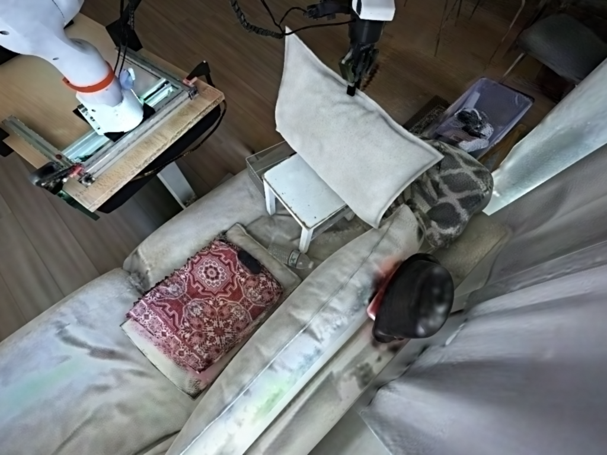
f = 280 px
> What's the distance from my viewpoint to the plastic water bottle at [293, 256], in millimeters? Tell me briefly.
Approximately 1108 millimetres.
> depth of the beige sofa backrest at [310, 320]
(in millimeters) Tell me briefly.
Roughly 732 millimetres.
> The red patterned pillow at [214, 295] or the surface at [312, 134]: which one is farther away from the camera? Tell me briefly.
The red patterned pillow at [214, 295], by depth.
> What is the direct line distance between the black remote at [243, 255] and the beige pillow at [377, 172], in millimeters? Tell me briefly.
My estimate is 583 millimetres.
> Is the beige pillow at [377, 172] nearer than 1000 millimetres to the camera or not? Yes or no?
yes
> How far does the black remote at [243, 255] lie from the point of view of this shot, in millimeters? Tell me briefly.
The depth is 1041 millimetres.
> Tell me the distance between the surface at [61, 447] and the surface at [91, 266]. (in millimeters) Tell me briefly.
The distance is about 881 millimetres.
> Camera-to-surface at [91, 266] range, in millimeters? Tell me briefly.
Around 1532 millimetres.
